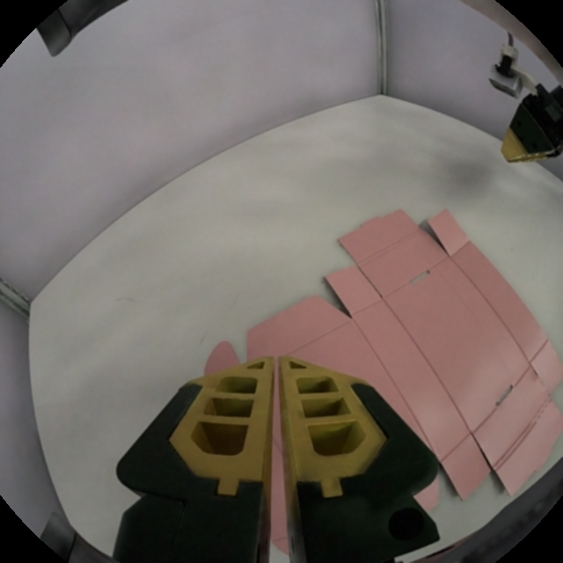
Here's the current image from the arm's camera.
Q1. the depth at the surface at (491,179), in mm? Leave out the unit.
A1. 292

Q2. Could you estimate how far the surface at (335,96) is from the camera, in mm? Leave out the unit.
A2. 555

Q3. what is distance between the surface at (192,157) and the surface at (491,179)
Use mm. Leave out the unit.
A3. 585

